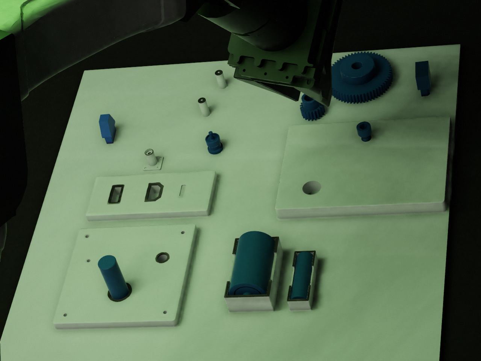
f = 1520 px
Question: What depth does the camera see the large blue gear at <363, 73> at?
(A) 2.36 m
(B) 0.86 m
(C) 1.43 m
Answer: C

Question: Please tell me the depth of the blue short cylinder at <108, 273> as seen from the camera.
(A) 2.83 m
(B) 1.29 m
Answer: B

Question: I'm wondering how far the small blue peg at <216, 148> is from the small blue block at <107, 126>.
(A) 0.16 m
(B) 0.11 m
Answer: B

